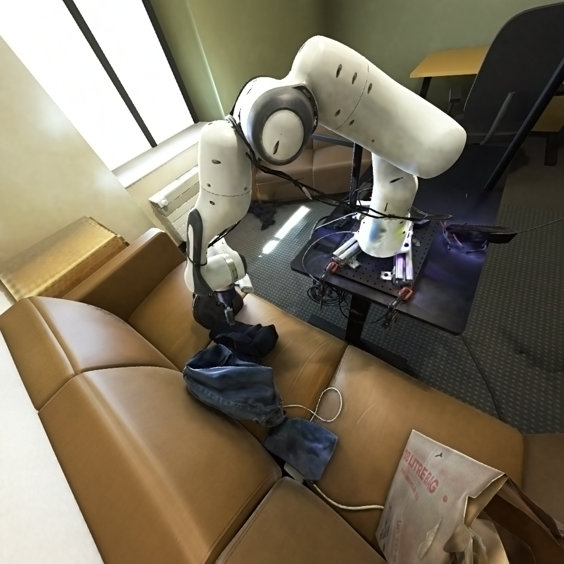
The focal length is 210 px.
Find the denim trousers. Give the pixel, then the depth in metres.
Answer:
[245, 384], 0.718 metres

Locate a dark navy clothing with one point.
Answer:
(238, 336)

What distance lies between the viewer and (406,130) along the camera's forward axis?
40.2cm

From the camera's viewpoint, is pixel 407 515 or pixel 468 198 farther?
pixel 468 198

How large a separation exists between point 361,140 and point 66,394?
97.1 centimetres

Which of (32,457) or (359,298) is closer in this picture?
(32,457)

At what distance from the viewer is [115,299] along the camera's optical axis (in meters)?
1.18

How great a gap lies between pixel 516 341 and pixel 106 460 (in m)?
1.88

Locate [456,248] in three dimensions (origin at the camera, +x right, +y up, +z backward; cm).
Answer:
(63.5, 12.3, -77.1)

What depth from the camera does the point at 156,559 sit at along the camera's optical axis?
36.7cm

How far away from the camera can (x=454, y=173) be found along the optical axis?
102.2 centimetres

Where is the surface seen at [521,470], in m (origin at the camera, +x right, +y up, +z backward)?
(0.701, -0.552, -0.622)

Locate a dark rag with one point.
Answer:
[266, 217]

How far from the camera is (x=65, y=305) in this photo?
35.63 inches

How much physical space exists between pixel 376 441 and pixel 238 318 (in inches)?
29.11

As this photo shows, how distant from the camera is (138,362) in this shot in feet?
2.61

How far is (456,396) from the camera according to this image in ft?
3.65

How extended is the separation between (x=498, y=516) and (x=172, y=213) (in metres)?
2.31

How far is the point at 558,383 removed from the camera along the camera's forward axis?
1.07 m

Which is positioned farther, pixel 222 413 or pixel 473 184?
pixel 473 184
